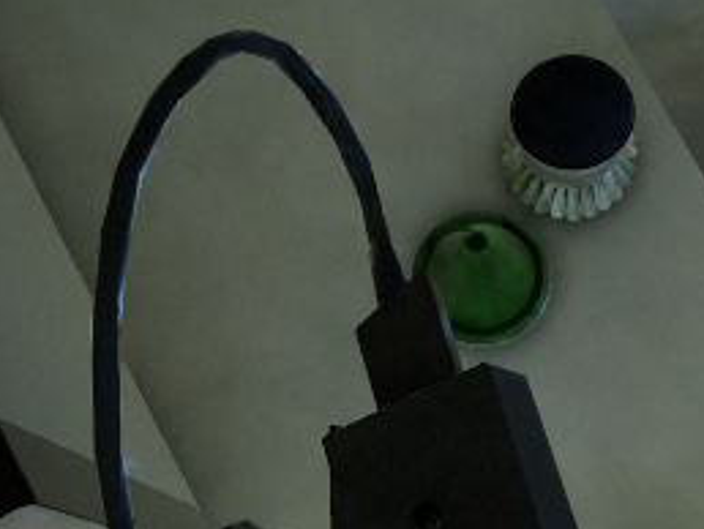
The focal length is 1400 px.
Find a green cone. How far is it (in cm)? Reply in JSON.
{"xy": [492, 309], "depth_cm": 68.4}
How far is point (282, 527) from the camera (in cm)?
68.9
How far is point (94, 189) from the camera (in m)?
0.75
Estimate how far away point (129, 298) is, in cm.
73.2
